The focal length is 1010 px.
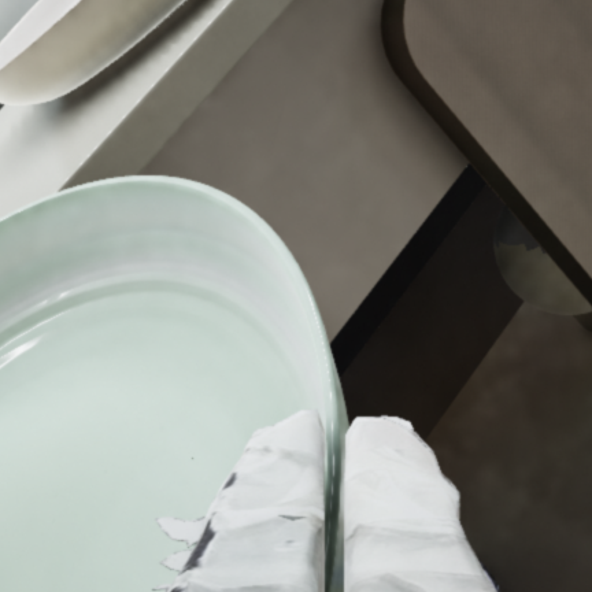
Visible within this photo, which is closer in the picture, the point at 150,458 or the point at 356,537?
the point at 356,537

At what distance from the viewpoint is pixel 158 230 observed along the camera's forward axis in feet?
0.714

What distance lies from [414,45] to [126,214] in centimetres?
15.8

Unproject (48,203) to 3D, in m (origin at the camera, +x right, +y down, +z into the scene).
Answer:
(-0.056, -0.021, 0.231)

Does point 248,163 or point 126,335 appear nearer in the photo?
point 126,335

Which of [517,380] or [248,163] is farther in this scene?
[517,380]

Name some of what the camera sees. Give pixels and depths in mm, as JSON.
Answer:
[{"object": "cream bowl", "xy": [100, 11], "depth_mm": 334}]

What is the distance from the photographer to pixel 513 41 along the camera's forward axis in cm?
36.0

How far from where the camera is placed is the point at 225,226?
0.194 metres

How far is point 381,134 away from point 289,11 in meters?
0.055

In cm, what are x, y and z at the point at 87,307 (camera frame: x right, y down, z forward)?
(-4.8, 0.3, 23.7)

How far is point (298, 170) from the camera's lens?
1.129 ft

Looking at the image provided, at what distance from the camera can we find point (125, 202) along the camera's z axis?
21.8 cm

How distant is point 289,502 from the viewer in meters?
0.108

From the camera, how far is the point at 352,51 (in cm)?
34.9

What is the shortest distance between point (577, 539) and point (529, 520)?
0.045 metres

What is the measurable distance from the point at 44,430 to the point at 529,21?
0.237 metres

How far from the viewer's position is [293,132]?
1.122ft
